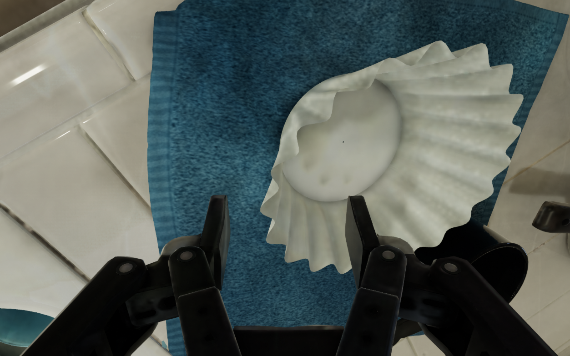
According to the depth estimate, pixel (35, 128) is 20.1 cm from the camera.
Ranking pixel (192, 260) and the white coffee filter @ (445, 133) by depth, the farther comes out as the white coffee filter @ (445, 133).
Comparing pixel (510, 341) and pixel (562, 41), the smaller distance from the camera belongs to pixel (510, 341).
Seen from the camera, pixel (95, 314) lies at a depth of 10.9 cm.
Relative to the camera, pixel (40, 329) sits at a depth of 42.4 cm.
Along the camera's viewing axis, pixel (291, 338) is 10.6 cm out.
